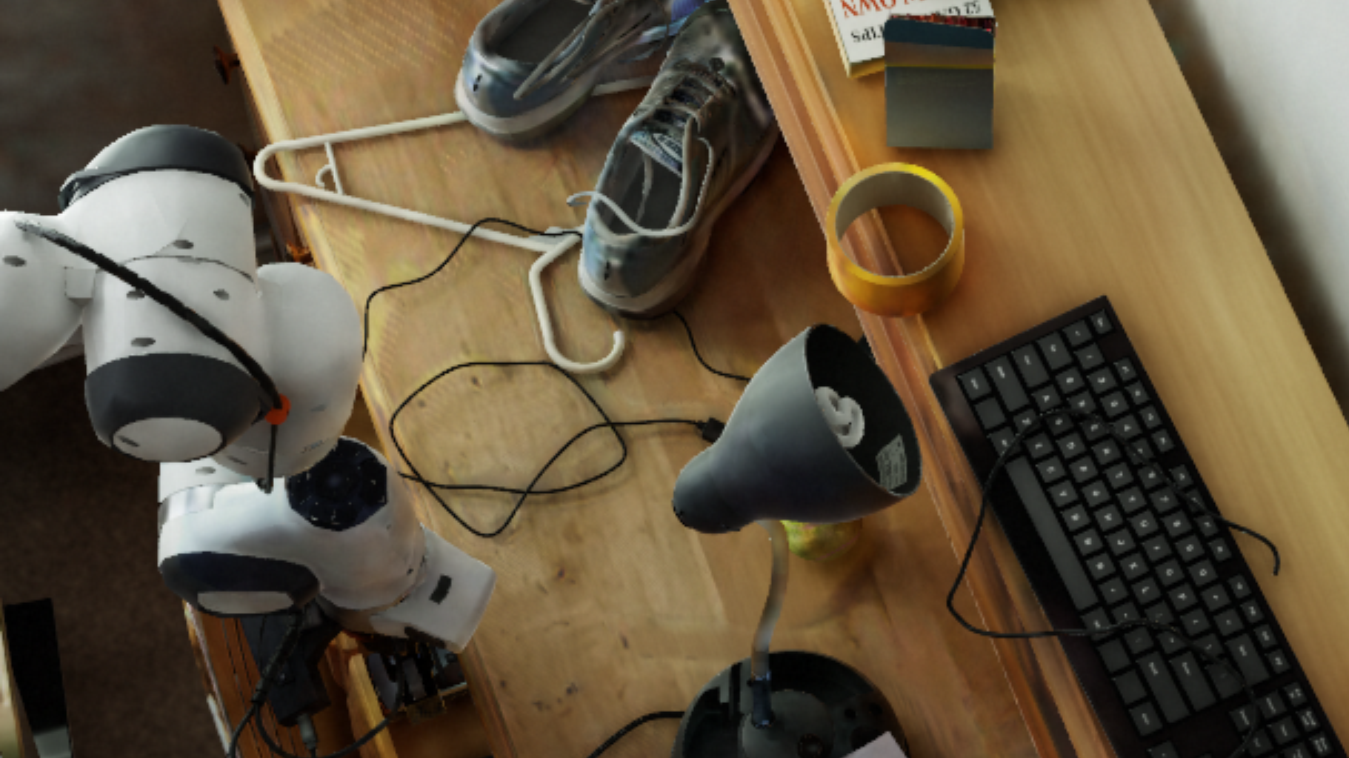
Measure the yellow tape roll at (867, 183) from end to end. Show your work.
Physical size ≈ 10.2 cm
Edges: (895, 162), (895, 317)
Size in pixels = 317 - 162 = 155 px
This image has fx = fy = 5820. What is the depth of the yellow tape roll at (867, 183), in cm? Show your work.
Distance from the camera = focal length * physical size / size in pixels = 5820 * 10.2 / 155 = 383.0 cm
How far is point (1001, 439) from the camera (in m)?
3.79
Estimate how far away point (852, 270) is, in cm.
381.5
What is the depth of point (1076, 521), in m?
3.76
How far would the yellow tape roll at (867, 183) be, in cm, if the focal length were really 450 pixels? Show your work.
Distance from the camera = focal length * physical size / size in pixels = 450 * 10.2 / 155 = 29.6 cm
